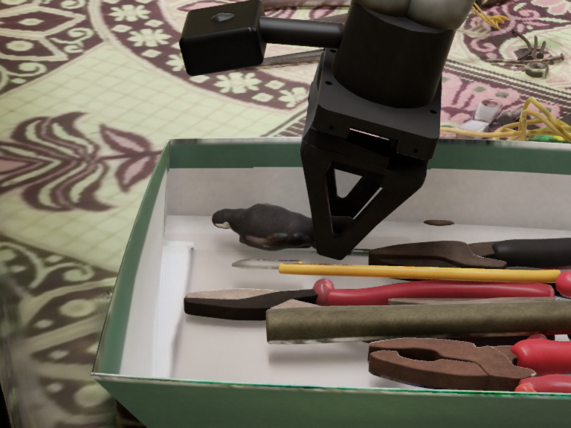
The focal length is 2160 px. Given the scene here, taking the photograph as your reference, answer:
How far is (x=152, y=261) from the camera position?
116.4cm

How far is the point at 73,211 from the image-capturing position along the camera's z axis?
1.26m

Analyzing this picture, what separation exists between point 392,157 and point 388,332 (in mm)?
100

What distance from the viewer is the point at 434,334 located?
1.10m

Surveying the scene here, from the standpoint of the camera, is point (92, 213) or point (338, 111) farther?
point (92, 213)

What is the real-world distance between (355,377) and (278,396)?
8.7cm

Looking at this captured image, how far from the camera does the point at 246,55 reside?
112.7 cm

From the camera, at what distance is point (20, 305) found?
1.16 meters

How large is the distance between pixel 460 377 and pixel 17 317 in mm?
247

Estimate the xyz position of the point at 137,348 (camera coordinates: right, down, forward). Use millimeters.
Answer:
(-74, 67, 1085)

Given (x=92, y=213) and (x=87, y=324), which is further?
(x=92, y=213)

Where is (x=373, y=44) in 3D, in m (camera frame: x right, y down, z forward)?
(0.045, -0.087, 1.114)

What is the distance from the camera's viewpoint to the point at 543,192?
122.8 cm

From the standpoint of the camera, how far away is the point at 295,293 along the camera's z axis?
3.749 feet

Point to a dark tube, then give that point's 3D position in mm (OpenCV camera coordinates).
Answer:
(438, 316), at (77, 52, 1095)

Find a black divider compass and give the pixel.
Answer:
(297, 56)

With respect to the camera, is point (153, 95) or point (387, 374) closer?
point (387, 374)

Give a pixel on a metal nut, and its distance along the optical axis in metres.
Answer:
(534, 72), 1.415 metres

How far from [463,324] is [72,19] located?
1.687ft

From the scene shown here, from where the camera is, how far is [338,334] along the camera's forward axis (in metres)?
1.09

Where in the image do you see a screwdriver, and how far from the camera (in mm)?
(305, 268), 1154 mm
